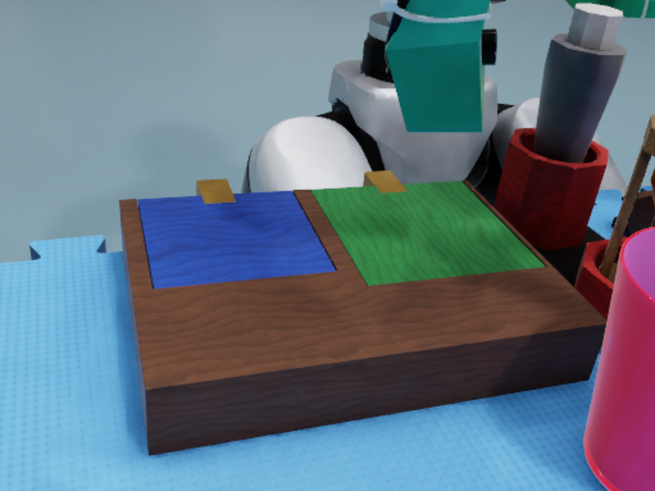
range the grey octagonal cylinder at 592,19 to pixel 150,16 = 194 cm.
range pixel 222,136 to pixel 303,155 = 89 cm.
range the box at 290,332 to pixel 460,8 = 13 cm.
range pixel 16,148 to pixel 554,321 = 121 cm.
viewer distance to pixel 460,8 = 25 cm.
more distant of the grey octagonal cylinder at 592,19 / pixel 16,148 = Pixel 16,148.
